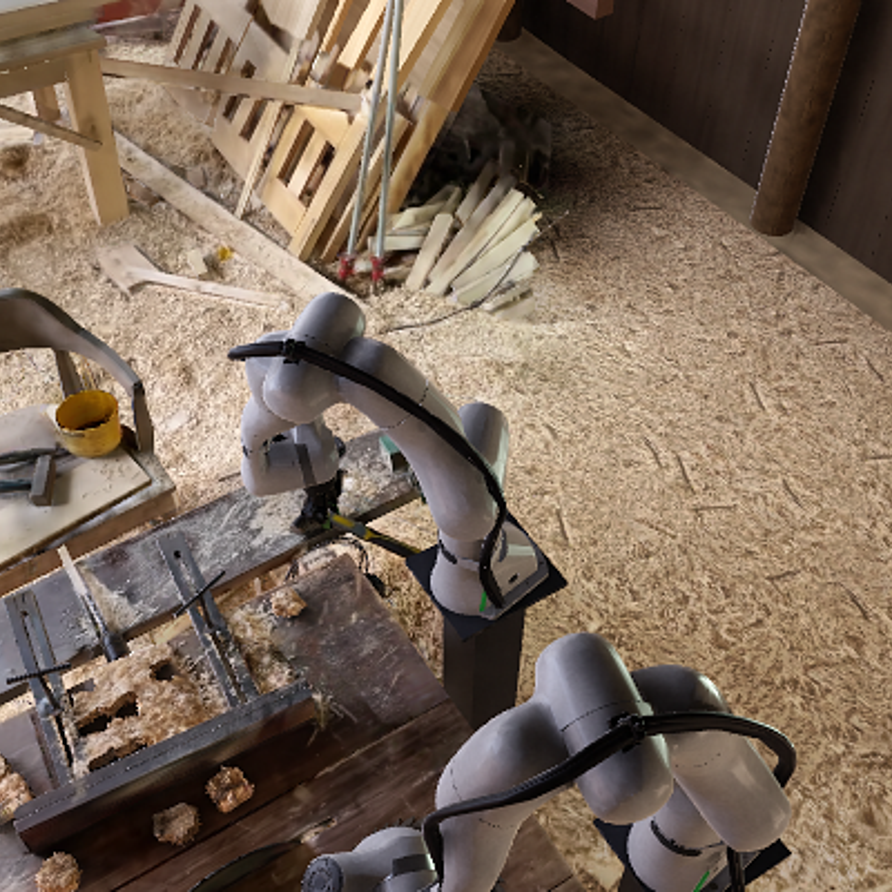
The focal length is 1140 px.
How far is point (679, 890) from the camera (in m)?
1.749
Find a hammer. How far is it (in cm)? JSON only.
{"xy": [47, 471], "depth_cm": 270.1}
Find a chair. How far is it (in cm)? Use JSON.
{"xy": [16, 531], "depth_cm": 262.3}
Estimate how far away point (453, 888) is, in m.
1.351
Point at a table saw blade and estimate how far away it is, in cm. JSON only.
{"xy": [208, 886], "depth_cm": 177.8}
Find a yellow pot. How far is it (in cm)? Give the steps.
Pixel: (92, 413)
Endpoints: (83, 390), (93, 459)
Size in the image = √((93 - 83)² + (459 - 390)²) = 70 px
True size ≈ 17.6 cm
Depth = focal length × true size / size in the image = 1140 × 17.6 / 70 = 286.6 cm
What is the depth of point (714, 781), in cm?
142.1
